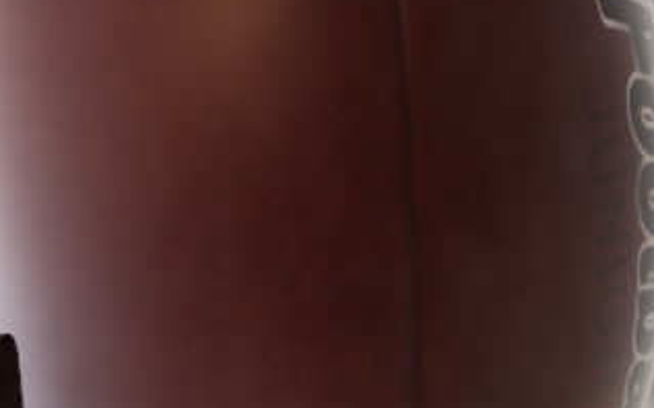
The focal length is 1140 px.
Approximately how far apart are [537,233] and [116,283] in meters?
0.06

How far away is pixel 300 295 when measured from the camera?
157 millimetres

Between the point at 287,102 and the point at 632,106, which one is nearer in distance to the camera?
the point at 287,102

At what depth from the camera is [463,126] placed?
15.8 centimetres

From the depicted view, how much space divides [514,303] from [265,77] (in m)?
0.05

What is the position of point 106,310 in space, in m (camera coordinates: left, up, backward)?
(0.031, -0.015, -0.162)

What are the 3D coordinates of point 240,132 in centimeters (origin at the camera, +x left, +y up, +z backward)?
(1.2, 1.0, -15.4)

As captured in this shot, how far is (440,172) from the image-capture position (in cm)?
15.8

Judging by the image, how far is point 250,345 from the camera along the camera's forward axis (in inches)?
6.25

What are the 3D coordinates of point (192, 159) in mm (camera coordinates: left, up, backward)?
(18, 6, -155)

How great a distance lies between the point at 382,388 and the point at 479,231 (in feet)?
0.09

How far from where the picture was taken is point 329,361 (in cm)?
15.9

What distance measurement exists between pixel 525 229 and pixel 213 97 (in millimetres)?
49

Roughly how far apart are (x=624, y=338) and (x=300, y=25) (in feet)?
0.25

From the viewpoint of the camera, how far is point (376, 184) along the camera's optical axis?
0.15 metres

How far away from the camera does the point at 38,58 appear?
16.2 cm

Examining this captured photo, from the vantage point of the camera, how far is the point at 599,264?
0.17m

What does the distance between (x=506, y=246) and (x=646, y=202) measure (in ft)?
0.11

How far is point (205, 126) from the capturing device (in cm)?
15.4
